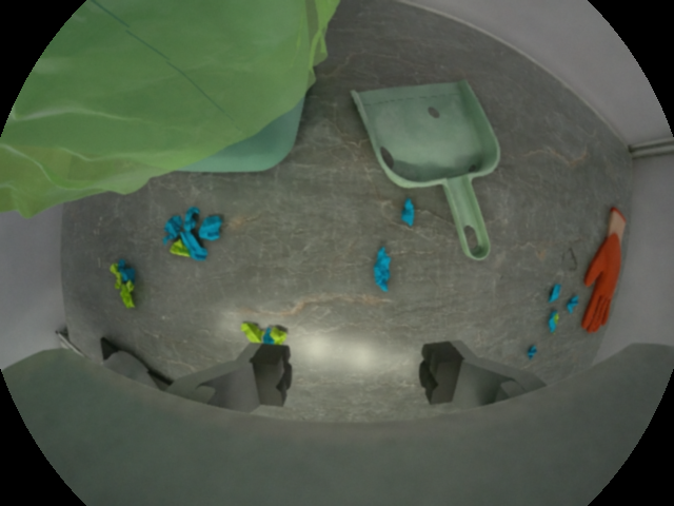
Roughly how far is the surface at (530, 180) from the green dustpan at (460, 122) in the actual scene (inches)? Around 4.7 inches.
What's the camera depth reading for the blue paper scrap at (384, 275) (inches)? Around 9.5 inches.
What depth does the camera see the orange glove at (602, 295) at (inches)? Around 9.2 inches.
Camera distance of the surface at (178, 186) (inches)? Around 9.6 inches.
When you look at this photo, can you tell me which of the two, the green dustpan at (460, 122) or the surface at (131, 331), is positioned farther away from the camera that took it? The surface at (131, 331).
